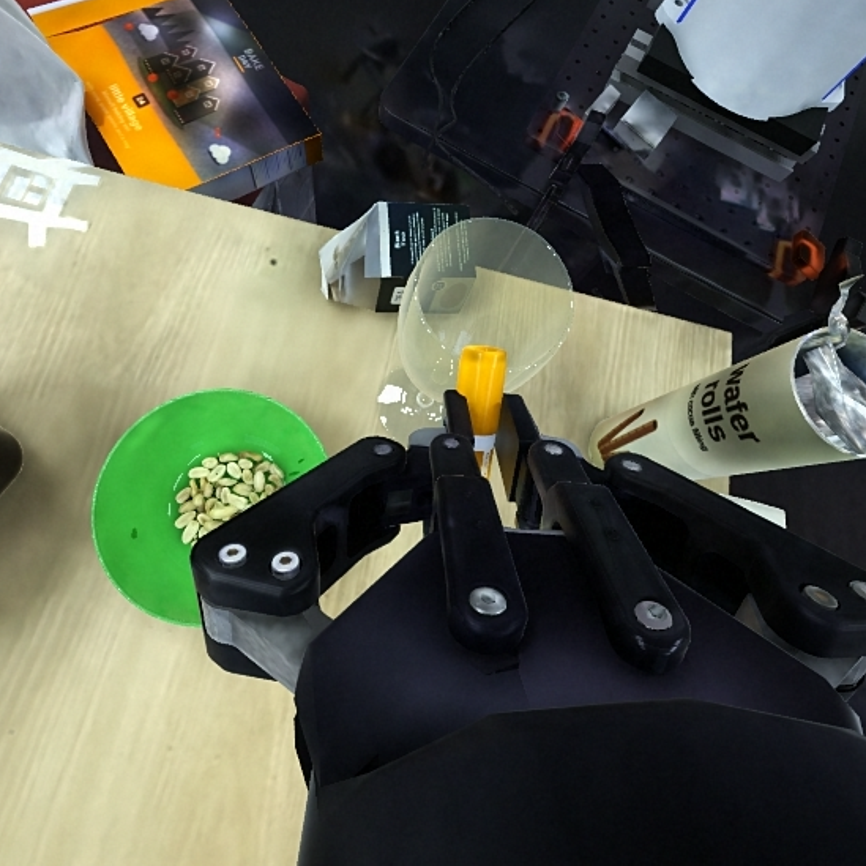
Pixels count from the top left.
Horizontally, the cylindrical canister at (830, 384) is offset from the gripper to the right.
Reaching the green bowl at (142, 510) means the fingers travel 21.8 centimetres left, 14.0 centimetres down and 11.6 centimetres forward.
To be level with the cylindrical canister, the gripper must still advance 7.4 centimetres.
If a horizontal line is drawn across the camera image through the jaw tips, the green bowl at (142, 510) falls below it.
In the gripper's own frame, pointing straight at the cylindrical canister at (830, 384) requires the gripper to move down.
